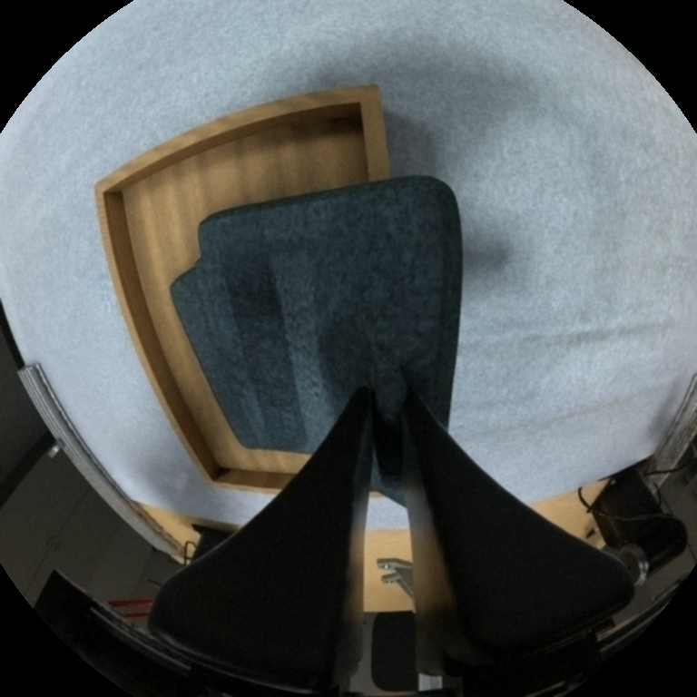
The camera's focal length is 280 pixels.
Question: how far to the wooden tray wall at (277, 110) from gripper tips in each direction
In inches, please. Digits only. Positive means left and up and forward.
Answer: [1.8, 4.2, 1.9]

